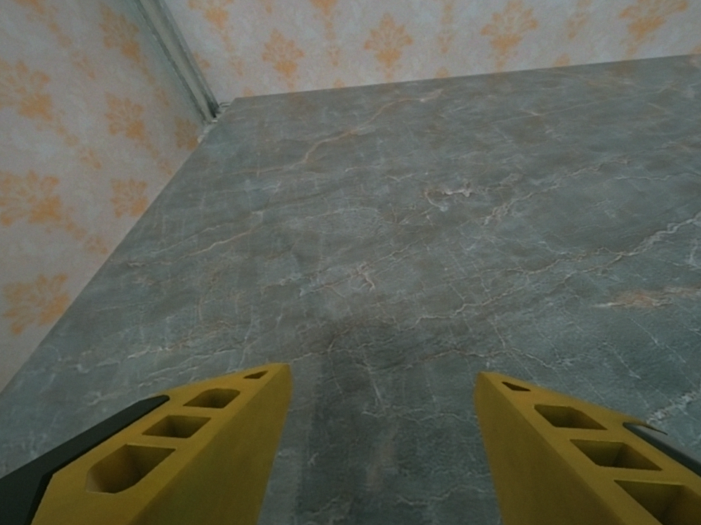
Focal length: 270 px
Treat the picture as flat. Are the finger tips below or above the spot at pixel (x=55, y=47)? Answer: below
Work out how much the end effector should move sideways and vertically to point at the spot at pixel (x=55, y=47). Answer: left: 0.317 meters, up: 0.165 meters
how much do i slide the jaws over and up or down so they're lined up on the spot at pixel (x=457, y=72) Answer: right: 0.091 meters, up: 0.169 meters
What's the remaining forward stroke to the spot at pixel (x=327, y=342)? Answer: 0.053 meters
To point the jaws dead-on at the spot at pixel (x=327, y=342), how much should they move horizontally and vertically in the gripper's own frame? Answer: left: 0.031 meters, down: 0.033 meters
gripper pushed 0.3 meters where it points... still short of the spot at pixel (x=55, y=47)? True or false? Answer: false
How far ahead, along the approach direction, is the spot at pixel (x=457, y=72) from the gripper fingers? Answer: 0.360 meters
